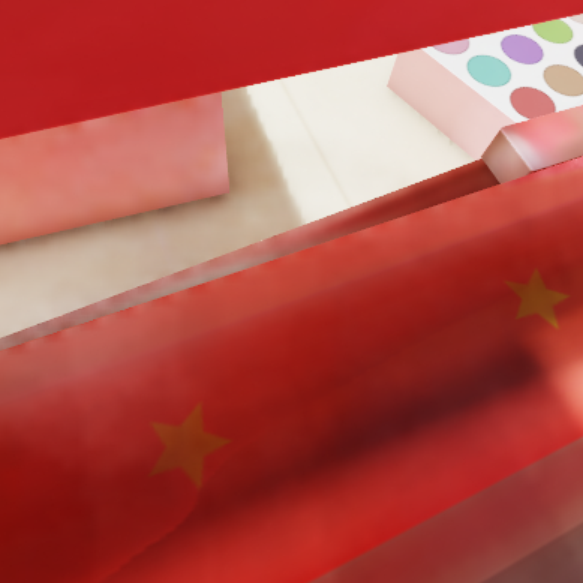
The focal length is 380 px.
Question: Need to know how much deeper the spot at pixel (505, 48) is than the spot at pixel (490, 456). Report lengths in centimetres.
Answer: Around 14.4 cm

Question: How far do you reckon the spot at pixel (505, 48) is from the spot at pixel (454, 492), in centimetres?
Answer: Around 23.2 cm

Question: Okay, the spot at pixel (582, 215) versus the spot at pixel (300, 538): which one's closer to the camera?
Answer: The spot at pixel (300, 538)

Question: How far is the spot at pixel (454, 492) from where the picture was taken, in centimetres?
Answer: Around 6.6 cm

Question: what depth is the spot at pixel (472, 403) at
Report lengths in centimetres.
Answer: Around 7.4 cm

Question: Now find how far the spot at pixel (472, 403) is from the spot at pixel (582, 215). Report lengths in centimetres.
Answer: Around 5.9 cm

